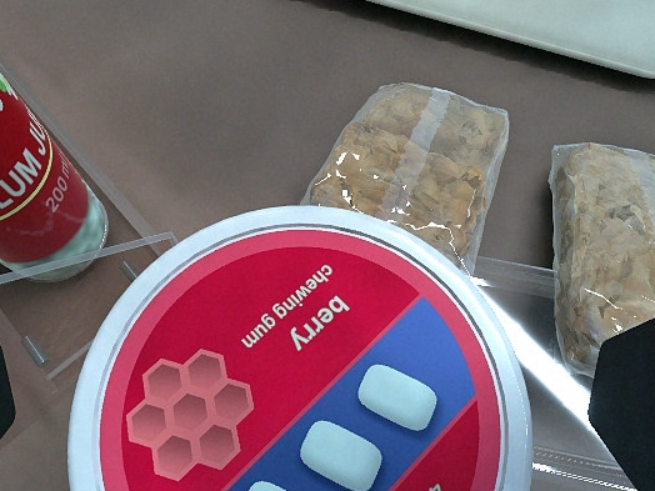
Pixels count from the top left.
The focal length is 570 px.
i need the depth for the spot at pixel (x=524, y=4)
12.5 in

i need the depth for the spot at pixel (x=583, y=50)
12.0 in

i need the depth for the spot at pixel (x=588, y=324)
7.8 in

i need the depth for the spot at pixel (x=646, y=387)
2.4 in

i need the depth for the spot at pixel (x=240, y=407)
2.6 in

